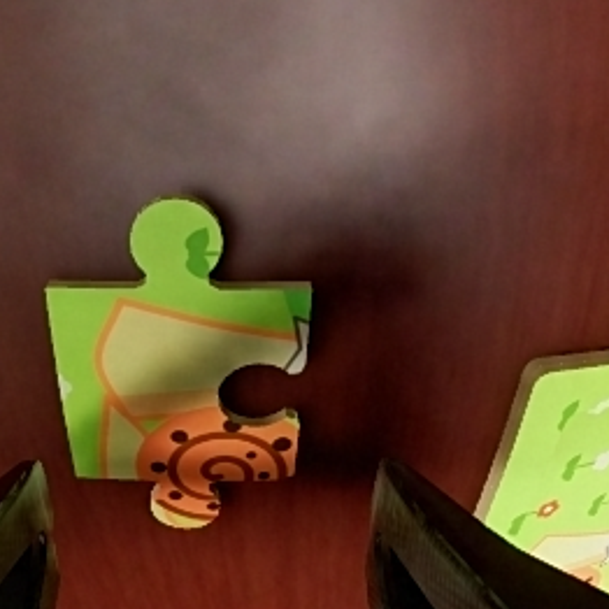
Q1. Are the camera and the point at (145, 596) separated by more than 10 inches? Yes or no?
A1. No.

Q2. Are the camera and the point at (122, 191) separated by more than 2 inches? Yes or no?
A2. Yes.

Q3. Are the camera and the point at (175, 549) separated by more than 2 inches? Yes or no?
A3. Yes.

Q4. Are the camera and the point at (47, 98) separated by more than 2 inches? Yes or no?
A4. Yes.

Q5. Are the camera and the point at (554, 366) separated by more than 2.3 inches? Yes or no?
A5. Yes.

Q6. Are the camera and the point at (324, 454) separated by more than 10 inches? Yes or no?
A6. No.

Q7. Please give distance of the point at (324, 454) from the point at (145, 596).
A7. 2.4 inches.

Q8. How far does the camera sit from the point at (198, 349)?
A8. 3.7 inches.

